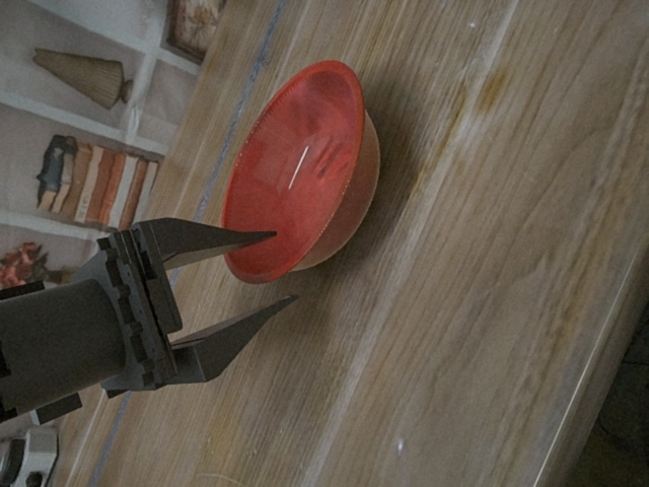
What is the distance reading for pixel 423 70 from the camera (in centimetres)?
29.6

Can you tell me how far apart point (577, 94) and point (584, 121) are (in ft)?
0.052

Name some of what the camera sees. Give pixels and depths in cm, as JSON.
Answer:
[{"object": "red bowl", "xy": [296, 165], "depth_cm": 37.0}]

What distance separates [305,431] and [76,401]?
155 millimetres

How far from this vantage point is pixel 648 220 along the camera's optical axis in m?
0.167

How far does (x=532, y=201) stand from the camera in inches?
8.12

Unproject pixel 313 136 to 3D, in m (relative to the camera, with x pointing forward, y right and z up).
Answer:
(0.357, -0.009, 0.089)

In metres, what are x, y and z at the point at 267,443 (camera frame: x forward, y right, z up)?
(0.307, -0.041, -0.143)

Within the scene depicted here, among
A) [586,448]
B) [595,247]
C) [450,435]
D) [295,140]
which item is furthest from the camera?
[586,448]

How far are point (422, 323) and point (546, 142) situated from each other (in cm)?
11.0

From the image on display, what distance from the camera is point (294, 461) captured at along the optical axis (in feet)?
0.918

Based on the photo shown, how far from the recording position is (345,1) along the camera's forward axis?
41.3 centimetres

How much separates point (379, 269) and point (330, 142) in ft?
0.423

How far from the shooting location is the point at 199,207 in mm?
555

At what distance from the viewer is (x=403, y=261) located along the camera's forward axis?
25.9cm

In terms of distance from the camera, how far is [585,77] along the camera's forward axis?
20.4 centimetres

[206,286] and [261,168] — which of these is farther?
[206,286]

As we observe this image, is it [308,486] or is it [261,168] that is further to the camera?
[261,168]
